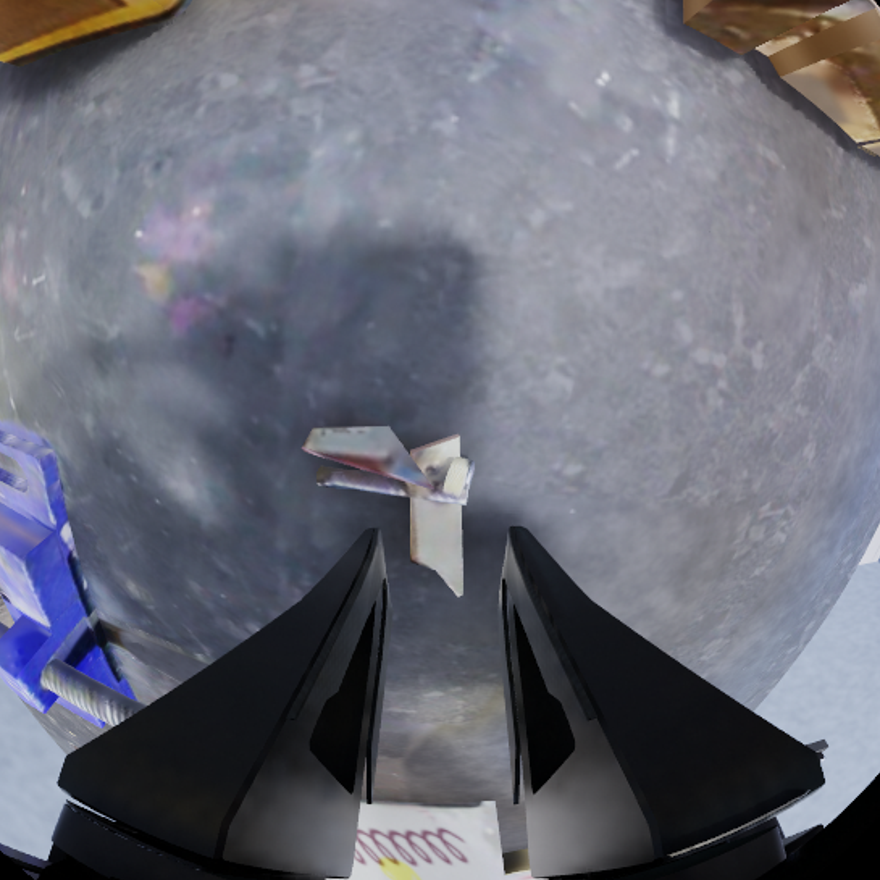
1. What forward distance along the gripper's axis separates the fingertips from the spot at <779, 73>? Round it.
About 3 cm, forward only.
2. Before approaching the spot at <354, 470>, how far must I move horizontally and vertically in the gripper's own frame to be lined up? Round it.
Go 2 cm to the left and 2 cm up.
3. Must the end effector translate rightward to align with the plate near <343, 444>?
no
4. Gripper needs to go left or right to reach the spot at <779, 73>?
The spot at <779, 73>? right.
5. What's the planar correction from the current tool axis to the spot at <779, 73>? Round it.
In gripper coordinates, pointing the fingers straight at the spot at <779, 73> calls for a shift of 9 cm to the right and 13 cm up.
